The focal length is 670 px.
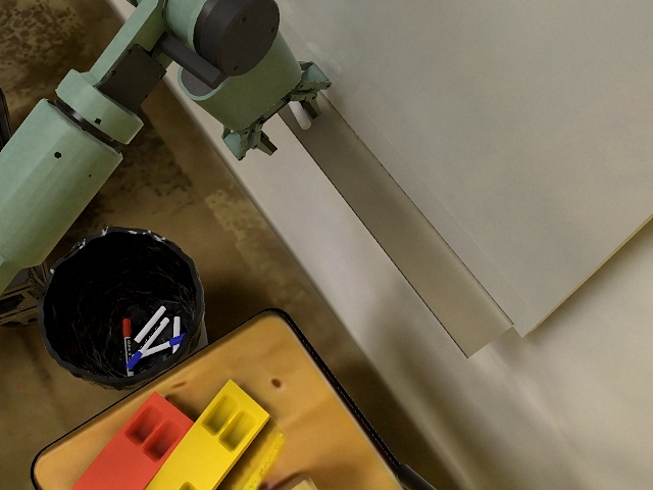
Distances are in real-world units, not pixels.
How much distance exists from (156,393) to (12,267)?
29.7 centimetres

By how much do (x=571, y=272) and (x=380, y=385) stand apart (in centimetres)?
98.4

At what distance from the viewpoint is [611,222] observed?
0.45m

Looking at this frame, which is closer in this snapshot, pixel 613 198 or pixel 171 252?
pixel 613 198

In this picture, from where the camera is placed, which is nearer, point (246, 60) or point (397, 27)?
point (246, 60)

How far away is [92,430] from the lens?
69.8 cm

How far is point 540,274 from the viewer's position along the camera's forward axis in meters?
0.57

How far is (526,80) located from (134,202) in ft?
4.38

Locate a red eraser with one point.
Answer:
(139, 446)

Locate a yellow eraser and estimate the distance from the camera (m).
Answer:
(204, 461), 0.661 m

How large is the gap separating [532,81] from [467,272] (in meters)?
0.29

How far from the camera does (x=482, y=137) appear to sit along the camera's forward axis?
53.2 cm

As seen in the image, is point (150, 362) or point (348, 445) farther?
point (150, 362)

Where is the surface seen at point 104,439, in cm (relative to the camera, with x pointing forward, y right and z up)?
(69.5, -23.2, -20.3)

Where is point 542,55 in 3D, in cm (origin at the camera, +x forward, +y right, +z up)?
(41.9, 13.6, 11.9)

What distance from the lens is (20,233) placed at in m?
0.42

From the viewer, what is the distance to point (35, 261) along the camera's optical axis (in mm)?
438

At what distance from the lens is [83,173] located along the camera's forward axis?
1.387 ft

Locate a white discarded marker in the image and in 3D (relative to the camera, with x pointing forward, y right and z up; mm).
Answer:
(136, 341), at (1462, -418, -212)

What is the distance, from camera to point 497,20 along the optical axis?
438 millimetres
